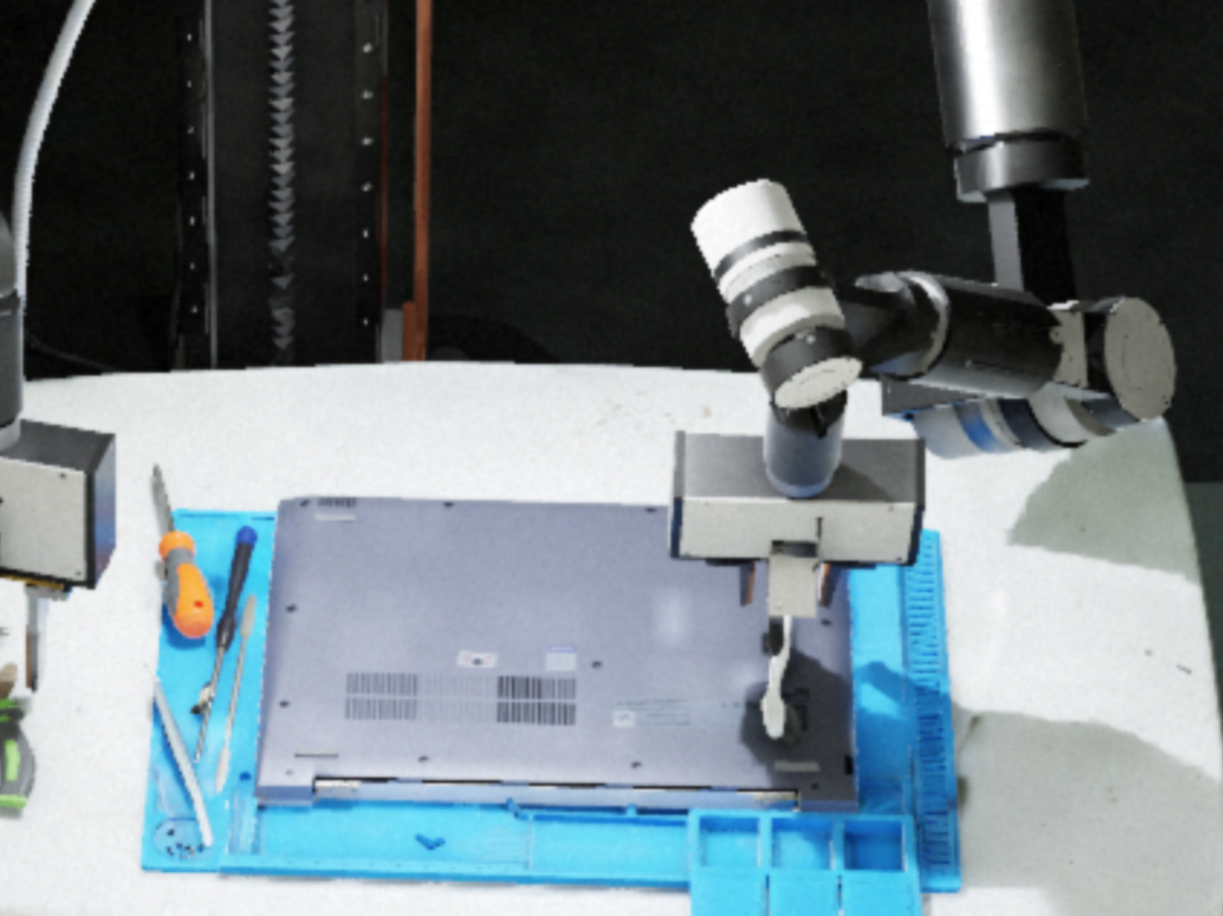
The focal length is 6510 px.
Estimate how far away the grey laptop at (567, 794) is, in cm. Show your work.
Physical span ≈ 28.0 cm
Opposite edges: (312, 791), (797, 797)
Apparent span = √((797 - 312)² + (797 - 791)²) = 485 px
Distance from the camera = focal length × physical span / apparent span = 6510 × 28.0 / 485 = 375.8 cm
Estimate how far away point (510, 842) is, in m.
3.75
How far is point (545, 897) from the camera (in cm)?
371.6
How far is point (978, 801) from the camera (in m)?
3.77
